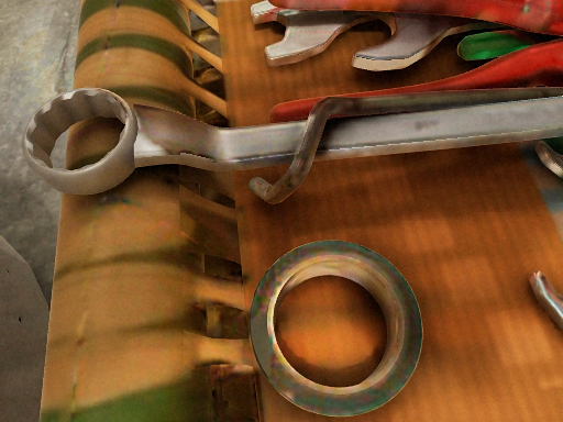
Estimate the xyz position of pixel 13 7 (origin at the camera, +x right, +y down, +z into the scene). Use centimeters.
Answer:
(-56.3, -42.9, 86.8)

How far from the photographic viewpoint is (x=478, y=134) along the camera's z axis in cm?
13.9

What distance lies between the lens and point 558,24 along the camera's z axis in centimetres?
16.8

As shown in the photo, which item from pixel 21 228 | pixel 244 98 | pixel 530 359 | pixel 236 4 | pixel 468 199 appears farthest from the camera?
pixel 21 228

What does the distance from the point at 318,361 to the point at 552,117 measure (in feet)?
0.377

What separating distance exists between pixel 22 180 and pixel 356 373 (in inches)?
28.39

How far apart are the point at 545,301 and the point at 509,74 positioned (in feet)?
0.283

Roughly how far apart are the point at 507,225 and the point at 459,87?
0.055 m

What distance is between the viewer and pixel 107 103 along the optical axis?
0.130 m

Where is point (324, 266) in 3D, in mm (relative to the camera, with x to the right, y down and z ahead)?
(14, 18, 136)

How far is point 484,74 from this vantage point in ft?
0.526

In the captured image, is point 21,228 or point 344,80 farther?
point 21,228

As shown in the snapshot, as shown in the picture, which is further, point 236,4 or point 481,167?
point 236,4

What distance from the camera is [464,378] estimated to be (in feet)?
0.426

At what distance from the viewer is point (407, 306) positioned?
12.3 centimetres

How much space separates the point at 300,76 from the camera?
0.185m

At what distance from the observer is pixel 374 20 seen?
0.200 metres
